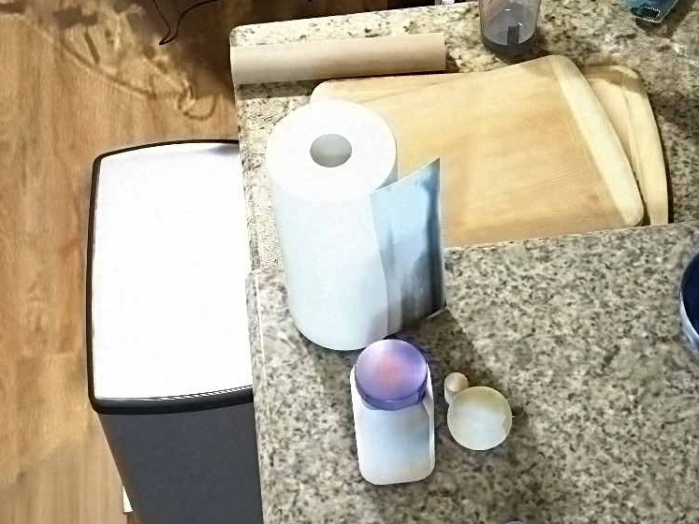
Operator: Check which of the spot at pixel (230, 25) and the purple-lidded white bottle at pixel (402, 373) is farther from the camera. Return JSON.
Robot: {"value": "spot at pixel (230, 25)"}
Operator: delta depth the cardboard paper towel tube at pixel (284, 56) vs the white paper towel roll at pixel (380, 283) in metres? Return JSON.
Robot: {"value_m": 0.42}
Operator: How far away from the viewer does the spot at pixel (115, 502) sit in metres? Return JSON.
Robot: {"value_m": 2.85}
